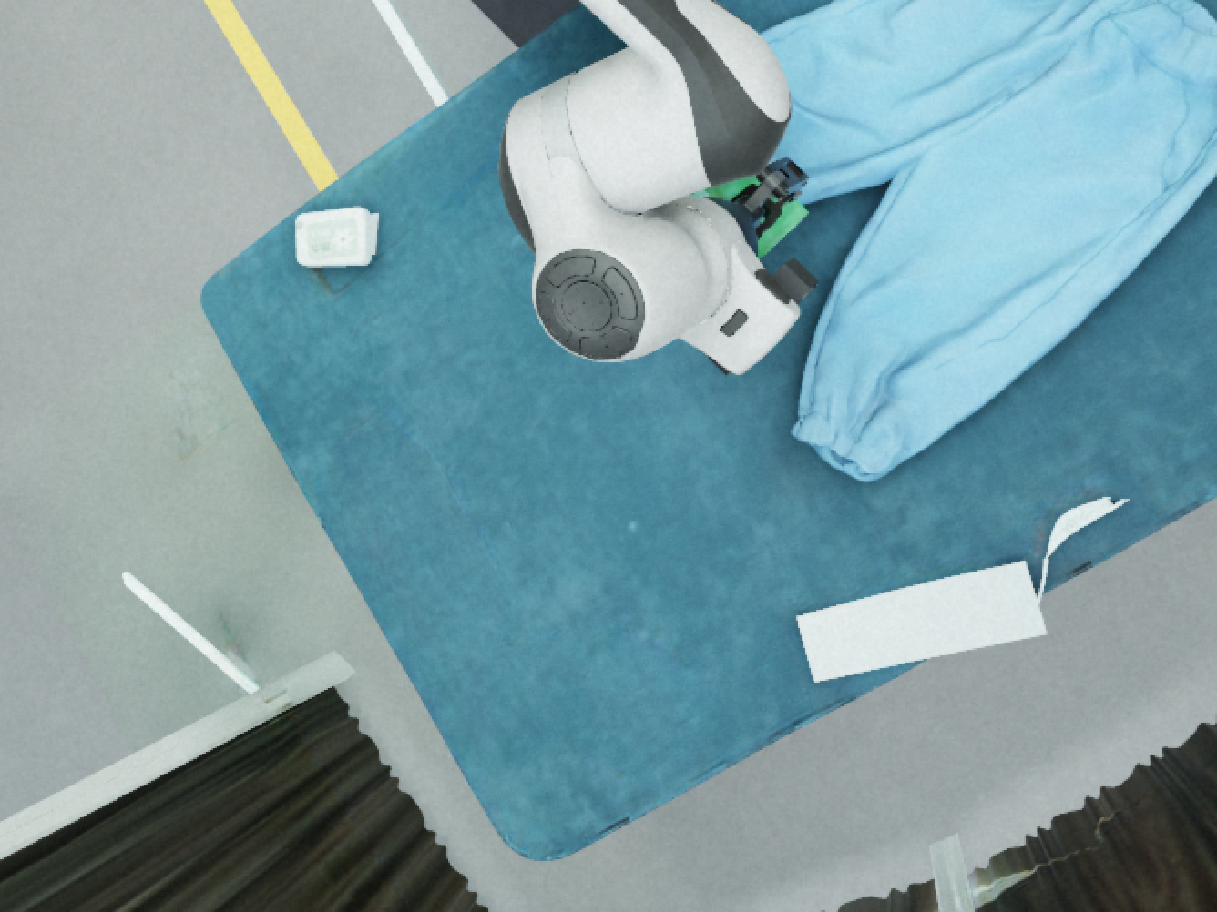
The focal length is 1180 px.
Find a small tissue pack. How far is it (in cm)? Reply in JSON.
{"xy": [314, 241], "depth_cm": 119.5}
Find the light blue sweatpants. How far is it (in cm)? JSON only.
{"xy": [1073, 50], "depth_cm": 100.3}
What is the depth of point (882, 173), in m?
1.05
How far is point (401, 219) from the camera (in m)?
1.20
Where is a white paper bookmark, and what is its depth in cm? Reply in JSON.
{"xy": [964, 621], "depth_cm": 105.4}
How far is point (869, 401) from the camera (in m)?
1.05
